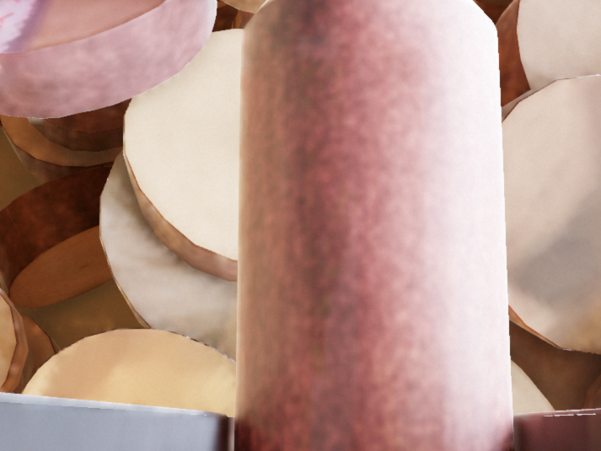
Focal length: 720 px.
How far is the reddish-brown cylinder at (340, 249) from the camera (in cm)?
7.8
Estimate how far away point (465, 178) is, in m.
0.076
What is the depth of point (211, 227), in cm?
15.4
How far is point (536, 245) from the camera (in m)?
0.160
